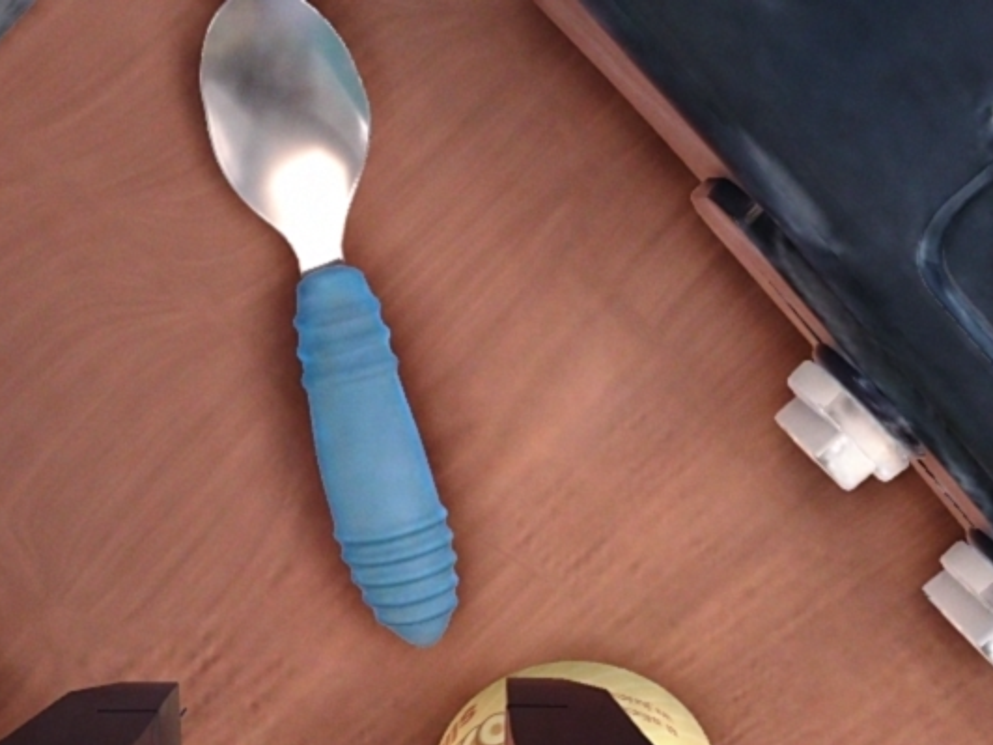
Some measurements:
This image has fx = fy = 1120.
Based on the wrist camera, what up or down move of the end effector aligns it with the spoon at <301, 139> (mm)? Tell me briefly.
Answer: I'd say 67 mm up.
Determine which is closer to the fingertips between pixel <766, 81> and pixel <982, 697>. Tell me briefly.
Answer: Pretty sure it's pixel <766, 81>.
Side offset from my fingertips to the spoon (mm)? Tell me briefly.
Answer: I'd say 16 mm to the left.
Determine the axial distance between the fingertips and the spoon. Use mm. Tell me briefly.
Answer: 112 mm from the fingertips.
How far ahead along the tool axis is pixel <829, 520> from the TCP (mm)? Tell me briefly.
Answer: 104 mm in the pointing direction.
